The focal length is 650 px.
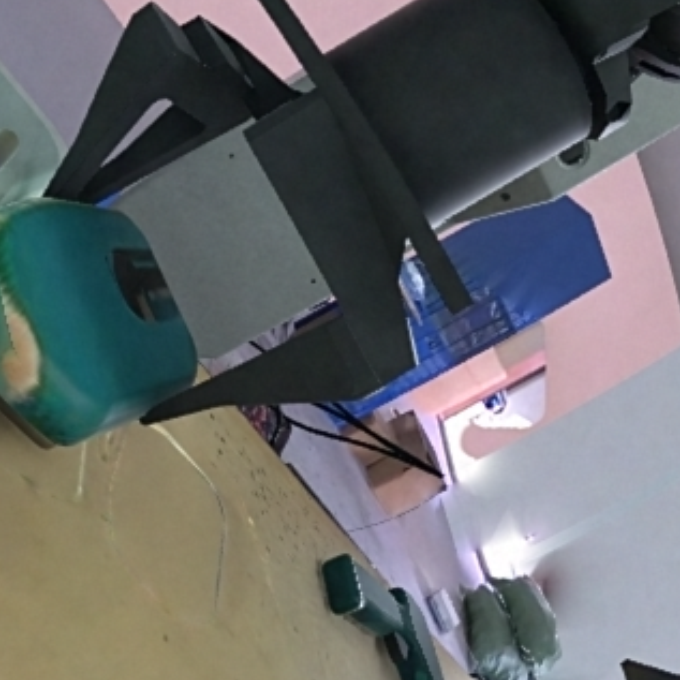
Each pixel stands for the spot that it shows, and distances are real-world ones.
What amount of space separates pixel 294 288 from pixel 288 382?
43.7 centimetres

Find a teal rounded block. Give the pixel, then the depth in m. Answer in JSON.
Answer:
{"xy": [50, 312], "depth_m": 0.147}

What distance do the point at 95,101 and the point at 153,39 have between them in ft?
0.09

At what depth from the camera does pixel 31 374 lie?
0.450 feet

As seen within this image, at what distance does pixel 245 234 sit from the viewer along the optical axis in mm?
563

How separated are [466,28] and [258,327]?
0.48 m

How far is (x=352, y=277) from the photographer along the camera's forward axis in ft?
0.49

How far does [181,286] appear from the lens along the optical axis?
1.904ft

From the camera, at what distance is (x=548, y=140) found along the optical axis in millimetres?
156

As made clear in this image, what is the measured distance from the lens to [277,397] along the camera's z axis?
159 mm

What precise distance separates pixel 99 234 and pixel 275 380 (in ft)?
0.25

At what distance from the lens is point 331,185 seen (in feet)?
0.48

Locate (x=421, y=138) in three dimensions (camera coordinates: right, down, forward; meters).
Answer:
(0.020, -0.047, 0.148)

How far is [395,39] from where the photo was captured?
0.15 metres

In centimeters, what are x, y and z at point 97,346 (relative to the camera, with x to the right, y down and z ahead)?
(-6.3, 0.2, 16.1)
